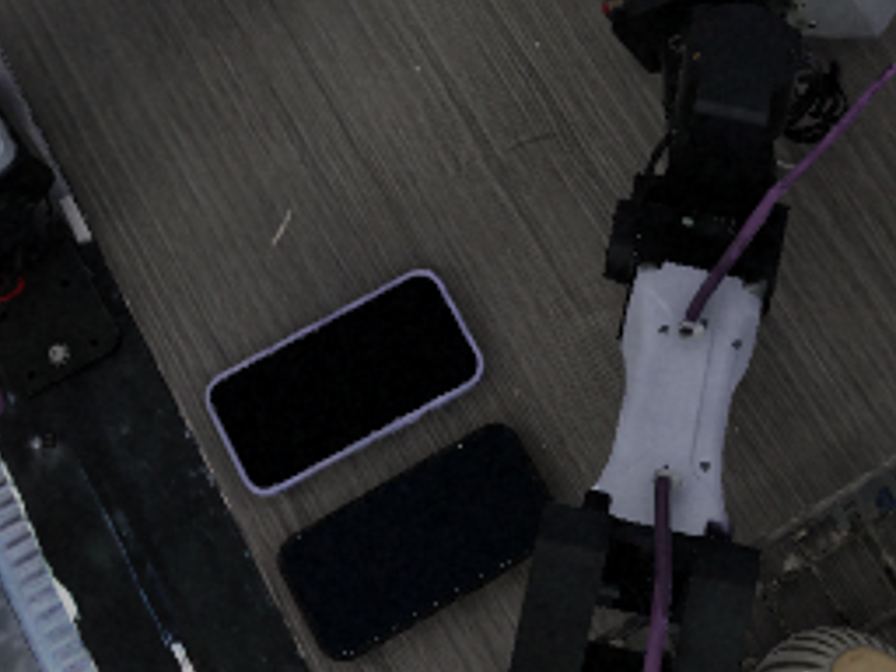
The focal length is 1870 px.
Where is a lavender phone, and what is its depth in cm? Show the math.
Location: (295, 407)
Opposite edges: (228, 445), (461, 319)
Size in the image = sqrt((461 - 228)^2 + (445 - 319)^2) = 265 px
Actual size: about 15.0 cm
Distance from the camera = focal length * actual size / size in the image = 1870 * 15.0 / 265 = 105.8 cm
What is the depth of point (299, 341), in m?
1.070
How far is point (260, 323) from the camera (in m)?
1.088
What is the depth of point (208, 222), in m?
1.107
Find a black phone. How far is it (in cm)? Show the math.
Location: (456, 530)
Opposite edges: (301, 609), (538, 474)
Size in the image = sqrt((538 - 301)^2 + (609 - 474)^2) = 273 px
Actual size: about 15.0 cm
Distance from the camera = focal length * actual size / size in the image = 1870 * 15.0 / 273 = 102.7 cm
